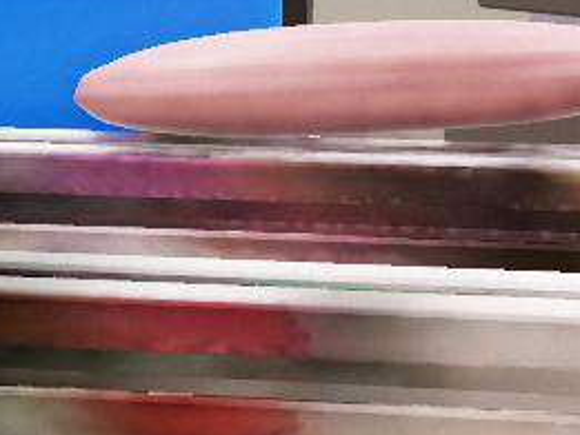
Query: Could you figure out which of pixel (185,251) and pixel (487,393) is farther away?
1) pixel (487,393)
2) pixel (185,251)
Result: 2
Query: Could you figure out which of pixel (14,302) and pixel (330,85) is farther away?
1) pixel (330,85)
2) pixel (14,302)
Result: 1
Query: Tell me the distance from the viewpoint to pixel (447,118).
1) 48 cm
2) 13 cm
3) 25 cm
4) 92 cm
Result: 1
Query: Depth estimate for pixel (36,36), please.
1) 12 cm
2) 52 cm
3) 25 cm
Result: 2
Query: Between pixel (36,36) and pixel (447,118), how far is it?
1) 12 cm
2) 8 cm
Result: 1
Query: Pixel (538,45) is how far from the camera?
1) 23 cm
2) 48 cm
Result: 2
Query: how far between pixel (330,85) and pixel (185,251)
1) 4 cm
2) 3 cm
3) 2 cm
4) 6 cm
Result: 4
